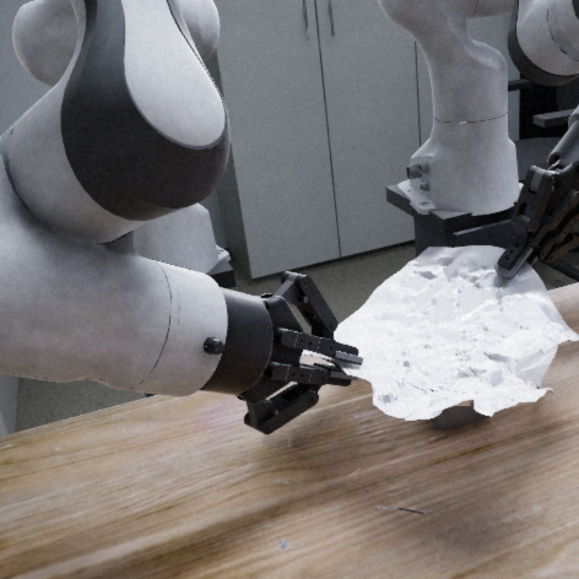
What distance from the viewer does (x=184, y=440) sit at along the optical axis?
0.709 meters

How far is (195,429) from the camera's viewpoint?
0.723 m

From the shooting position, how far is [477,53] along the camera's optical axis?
3.386ft

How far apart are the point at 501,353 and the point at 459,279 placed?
150 millimetres

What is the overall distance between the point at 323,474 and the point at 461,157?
24.54 inches

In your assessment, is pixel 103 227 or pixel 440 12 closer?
pixel 103 227

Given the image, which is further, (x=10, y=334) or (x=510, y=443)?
(x=510, y=443)

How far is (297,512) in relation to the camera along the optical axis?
600 millimetres

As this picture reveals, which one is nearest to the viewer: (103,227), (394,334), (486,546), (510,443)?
(103,227)

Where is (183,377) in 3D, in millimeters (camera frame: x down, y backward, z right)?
(57, -471, -68)

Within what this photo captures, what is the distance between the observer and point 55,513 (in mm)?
635

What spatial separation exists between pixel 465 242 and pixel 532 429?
500mm

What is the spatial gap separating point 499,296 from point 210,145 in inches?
16.60

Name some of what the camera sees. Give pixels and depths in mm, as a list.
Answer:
- aluminum foil (463, 313): 718 mm

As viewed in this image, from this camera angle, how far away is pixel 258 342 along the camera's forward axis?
1.664 ft

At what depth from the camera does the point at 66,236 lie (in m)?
0.444

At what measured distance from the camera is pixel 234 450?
685 mm

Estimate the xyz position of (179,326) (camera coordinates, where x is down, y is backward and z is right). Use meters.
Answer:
(0.023, -0.455, -0.068)
